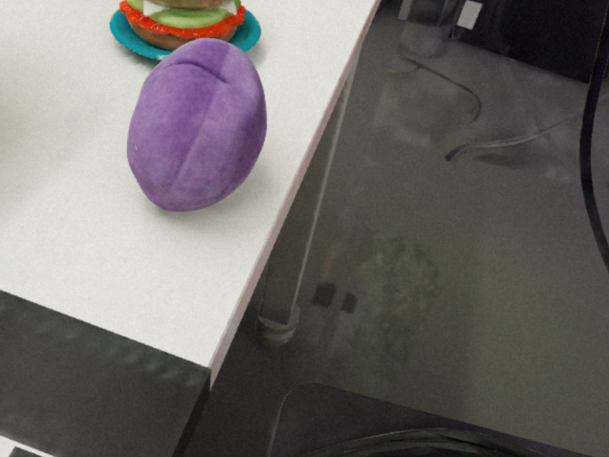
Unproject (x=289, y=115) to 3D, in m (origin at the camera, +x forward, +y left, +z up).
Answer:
(0.338, 0.009, 0.070)

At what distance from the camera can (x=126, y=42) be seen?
34.3 cm

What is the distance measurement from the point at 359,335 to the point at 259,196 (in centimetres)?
91.1

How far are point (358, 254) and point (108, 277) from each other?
3.570 ft

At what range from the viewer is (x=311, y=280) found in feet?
4.03

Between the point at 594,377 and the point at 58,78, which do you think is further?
the point at 594,377

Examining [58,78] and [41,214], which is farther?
[58,78]

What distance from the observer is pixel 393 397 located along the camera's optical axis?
3.506 feet

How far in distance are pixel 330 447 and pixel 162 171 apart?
13.5 centimetres

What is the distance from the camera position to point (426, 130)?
1.70 m

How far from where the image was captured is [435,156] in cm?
161.3

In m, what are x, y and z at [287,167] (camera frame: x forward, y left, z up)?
(0.305, 0.010, 0.034)

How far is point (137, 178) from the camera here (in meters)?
0.24

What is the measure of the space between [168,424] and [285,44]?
0.937 feet

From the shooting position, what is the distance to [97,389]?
203mm

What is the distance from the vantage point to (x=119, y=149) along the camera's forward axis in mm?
293

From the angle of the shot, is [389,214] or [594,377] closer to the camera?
[594,377]
